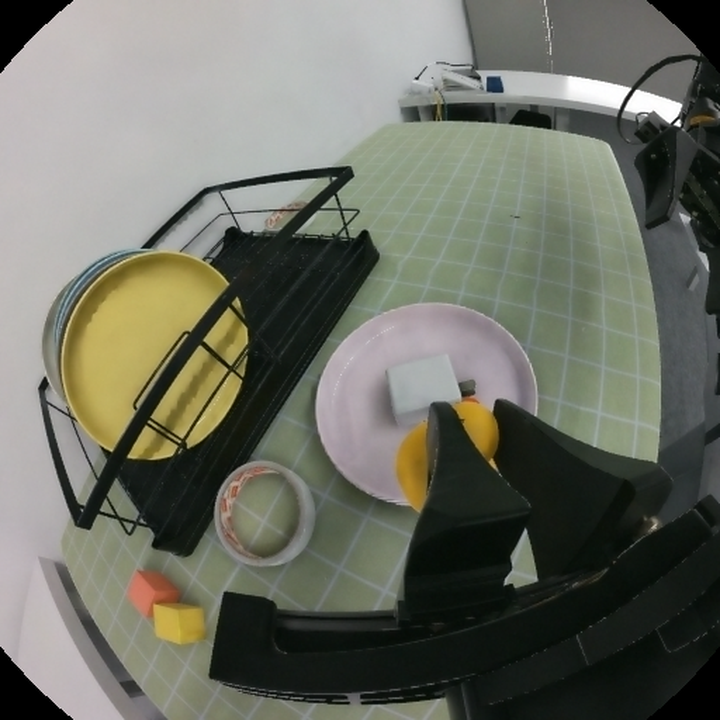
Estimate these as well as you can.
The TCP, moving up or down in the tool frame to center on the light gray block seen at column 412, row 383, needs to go 4.3 cm down.
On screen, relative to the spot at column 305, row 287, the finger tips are lower.
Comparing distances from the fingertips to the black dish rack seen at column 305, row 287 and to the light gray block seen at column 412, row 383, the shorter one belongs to the light gray block.
